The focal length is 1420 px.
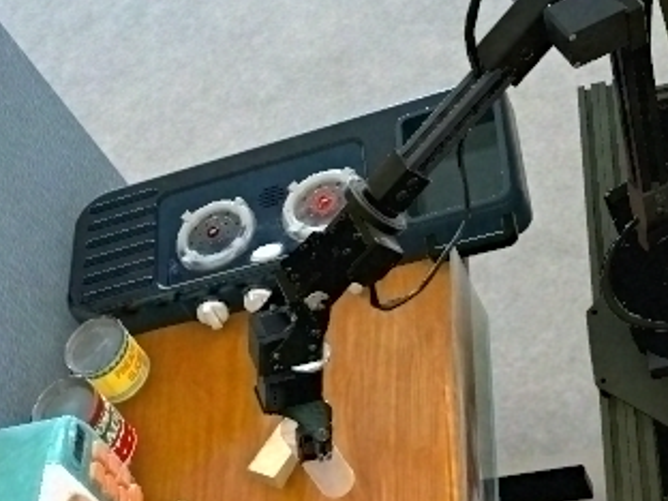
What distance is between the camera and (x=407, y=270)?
1339 millimetres

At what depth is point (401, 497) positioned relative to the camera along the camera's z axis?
1190 millimetres

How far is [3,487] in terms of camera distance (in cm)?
114.6

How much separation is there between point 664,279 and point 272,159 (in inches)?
19.33

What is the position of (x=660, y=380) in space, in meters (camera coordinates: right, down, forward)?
(0.256, 0.102, 1.149)

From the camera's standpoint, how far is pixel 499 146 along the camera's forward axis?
133.3cm

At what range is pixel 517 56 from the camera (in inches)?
35.74

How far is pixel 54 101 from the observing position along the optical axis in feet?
4.945

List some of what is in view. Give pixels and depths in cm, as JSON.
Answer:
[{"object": "tall cylinder", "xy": [332, 474], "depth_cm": 111.9}, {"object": "yellow pineapple can", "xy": [123, 373], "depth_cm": 133.9}]

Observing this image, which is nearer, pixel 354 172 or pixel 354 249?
pixel 354 249

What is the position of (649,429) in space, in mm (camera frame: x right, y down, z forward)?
(247, 140, 1146)

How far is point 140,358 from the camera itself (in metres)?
1.359

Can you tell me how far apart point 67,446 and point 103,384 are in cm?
17.9

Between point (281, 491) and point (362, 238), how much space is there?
375 millimetres

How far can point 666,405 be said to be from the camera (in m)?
1.133

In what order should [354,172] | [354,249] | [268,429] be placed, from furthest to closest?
[354,172] → [268,429] → [354,249]

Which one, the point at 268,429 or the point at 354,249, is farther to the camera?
the point at 268,429

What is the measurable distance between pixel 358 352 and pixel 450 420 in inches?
4.81
